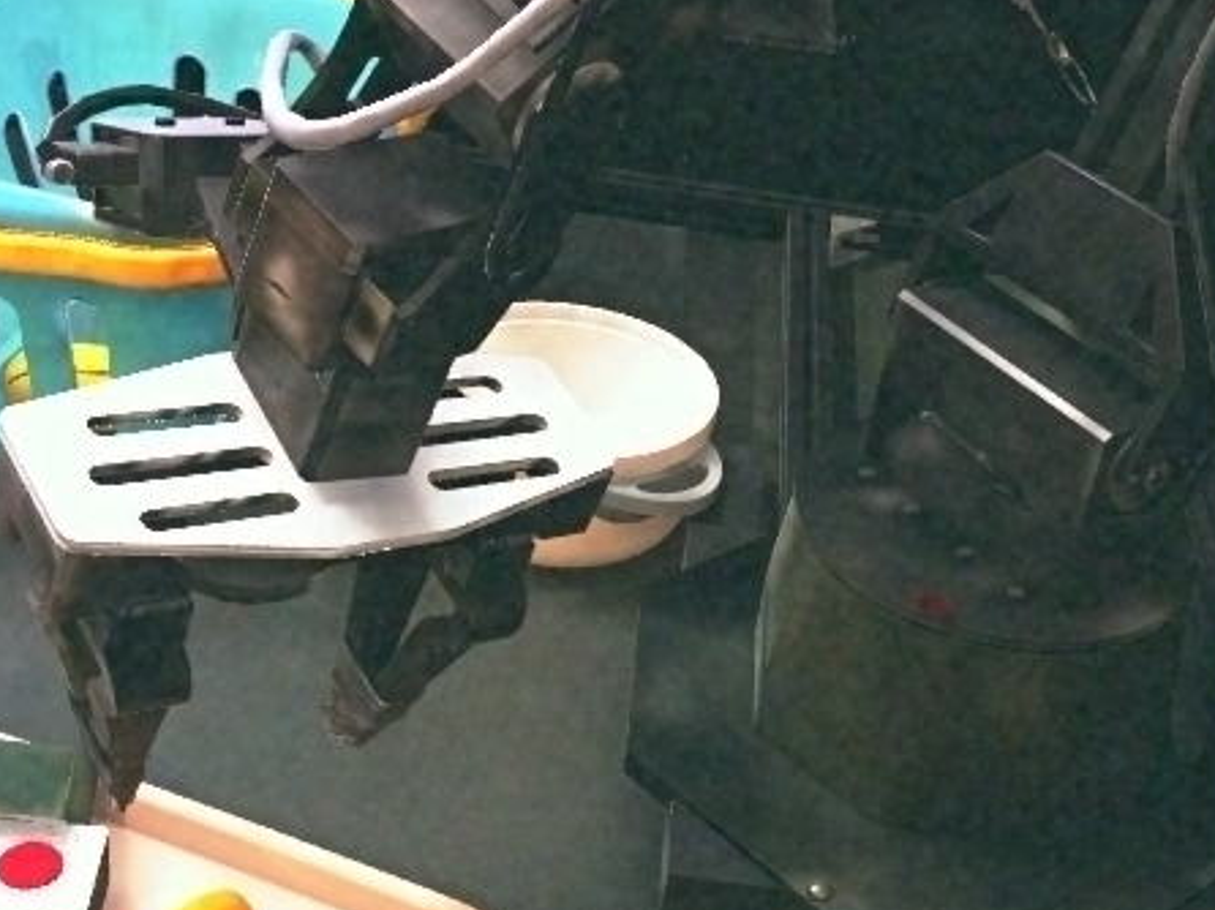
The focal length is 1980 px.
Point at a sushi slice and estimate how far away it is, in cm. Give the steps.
Position in the image: (42, 783)
Endpoints: (12, 819), (20, 741)
Apparent size = √((20 − 12)² + (819 − 741)²) = 78 px
Actual size ≈ 2.2 cm
Depth = focal length × actual size ÷ apparent size = 1980 × 2.2 ÷ 78 = 55.8 cm
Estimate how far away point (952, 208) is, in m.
0.582
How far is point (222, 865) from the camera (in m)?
0.597
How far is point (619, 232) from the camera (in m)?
0.994
